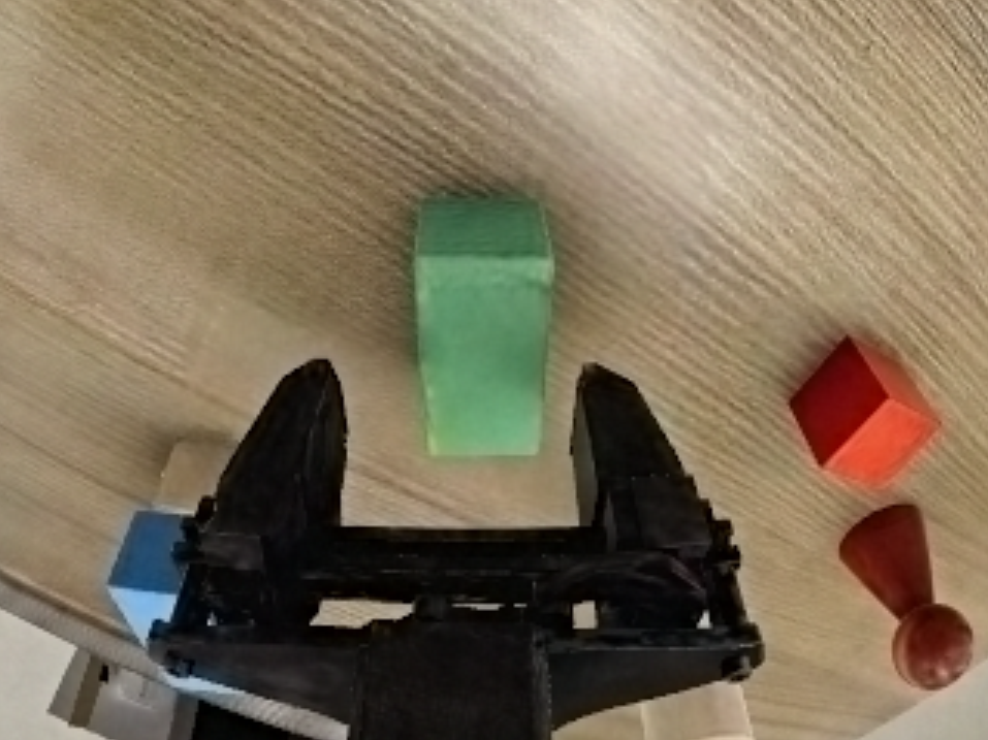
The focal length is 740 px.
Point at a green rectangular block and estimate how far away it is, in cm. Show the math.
Pixel: (484, 366)
Endpoints: (484, 198), (484, 455)
Size in the image = 455 − 198 = 257 px
Real size ≈ 6.3 cm
Depth = focal length × real size ÷ size in the image = 740 × 6.3 ÷ 257 = 18.1 cm
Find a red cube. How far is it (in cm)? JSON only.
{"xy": [865, 391], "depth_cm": 18.4}
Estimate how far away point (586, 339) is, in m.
0.199
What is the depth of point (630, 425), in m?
0.136
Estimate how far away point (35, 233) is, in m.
0.178
